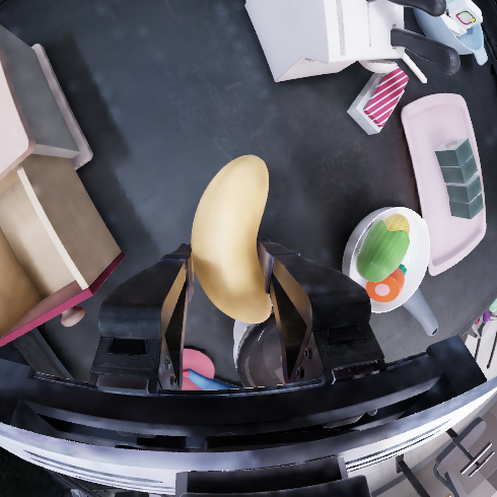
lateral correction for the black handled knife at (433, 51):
0.122 m to the right.
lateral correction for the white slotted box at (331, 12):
0.063 m to the right.
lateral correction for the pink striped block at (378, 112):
0.153 m to the right.
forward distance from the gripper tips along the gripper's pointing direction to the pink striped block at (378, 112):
0.118 m.
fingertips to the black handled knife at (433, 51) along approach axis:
0.014 m.
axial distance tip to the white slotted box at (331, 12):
0.041 m.
